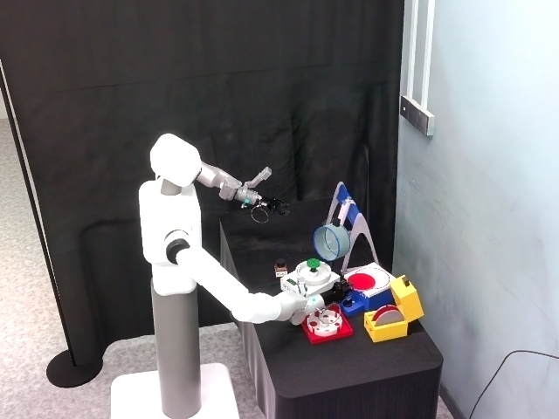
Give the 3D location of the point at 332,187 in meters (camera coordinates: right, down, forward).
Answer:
(0.261, -0.110, 3.125)

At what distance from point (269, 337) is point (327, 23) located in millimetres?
1325

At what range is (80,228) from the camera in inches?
114.95

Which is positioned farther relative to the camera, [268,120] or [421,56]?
[268,120]

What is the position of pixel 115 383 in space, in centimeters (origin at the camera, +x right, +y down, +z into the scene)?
(-71.2, 75.7, 274.5)

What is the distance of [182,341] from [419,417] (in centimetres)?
90.8

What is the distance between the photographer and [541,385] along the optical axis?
2.15m

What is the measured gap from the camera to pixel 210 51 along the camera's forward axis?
8.685ft

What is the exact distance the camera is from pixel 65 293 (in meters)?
2.99

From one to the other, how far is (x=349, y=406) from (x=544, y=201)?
3.018ft

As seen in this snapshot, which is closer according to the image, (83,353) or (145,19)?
(145,19)

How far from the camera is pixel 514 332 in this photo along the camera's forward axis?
7.411ft

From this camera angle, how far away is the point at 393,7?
2697mm

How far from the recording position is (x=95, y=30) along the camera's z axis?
2466 millimetres

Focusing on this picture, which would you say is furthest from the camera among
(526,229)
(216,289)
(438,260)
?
(438,260)

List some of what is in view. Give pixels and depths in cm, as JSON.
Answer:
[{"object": "wafer", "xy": [390, 315], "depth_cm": 223.1}, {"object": "yellow box", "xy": [409, 303], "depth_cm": 220.3}]

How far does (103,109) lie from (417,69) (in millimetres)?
1340

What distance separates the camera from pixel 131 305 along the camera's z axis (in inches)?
127.94
